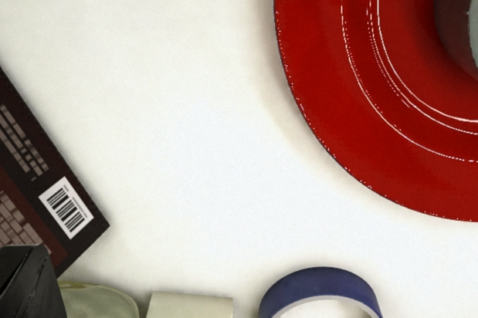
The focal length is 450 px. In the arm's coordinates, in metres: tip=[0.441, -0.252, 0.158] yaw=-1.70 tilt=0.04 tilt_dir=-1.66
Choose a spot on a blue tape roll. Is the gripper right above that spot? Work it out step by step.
Blue tape roll: at (366, 299)
Going straight down, the gripper lands at: (271, 48)
Error right in the image ~ 0.059 m
Error up in the image ~ -0.162 m
Image right, in the arm's axes = (cos(yaw), sin(yaw)) = (cos(-1.70), sin(-1.70)) = (-0.129, -0.992)
Image up, in the arm's axes = (-sin(yaw), cos(yaw)) = (0.992, -0.129)
Move = error right * image right + error up * image up = 0.059 * (-0.129, -0.992) + (-0.162) * (0.992, -0.129) = (-0.168, -0.038) m
Target = tip + move = (0.441, -0.252) + (-0.168, -0.038) = (0.273, -0.290) m
Distance to move = sqrt((-0.168)**2 + (-0.038)**2) = 0.172 m
Lined up (within 0.02 m)? 0.172 >= 0.02, so no
